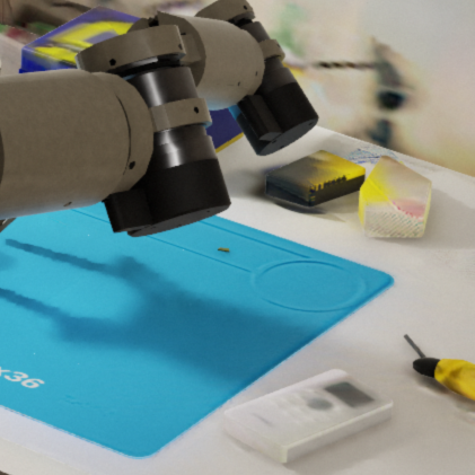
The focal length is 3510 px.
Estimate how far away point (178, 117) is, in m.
2.48
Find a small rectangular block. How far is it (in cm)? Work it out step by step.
Pixel: (315, 181)
Edge pixels: (267, 195), (356, 164)
Size in the image = √((356 − 267)² + (195 − 164)²) = 94 px
Physical size ≈ 8.4 cm
Depth = focal length × physical size / size in the image = 3510 × 8.4 / 94 = 313.7 cm
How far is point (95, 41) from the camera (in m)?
3.14
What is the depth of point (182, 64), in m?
2.58
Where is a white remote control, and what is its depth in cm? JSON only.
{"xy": [279, 416], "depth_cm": 268.6}
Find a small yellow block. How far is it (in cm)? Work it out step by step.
Pixel: (401, 200)
Edge pixels: (359, 194), (430, 200)
Size in the image = √((430 − 359)² + (200 − 194)²) = 71 px
Physical size ≈ 6.1 cm
Depth = focal length × physical size / size in the image = 3510 × 6.1 / 71 = 301.6 cm
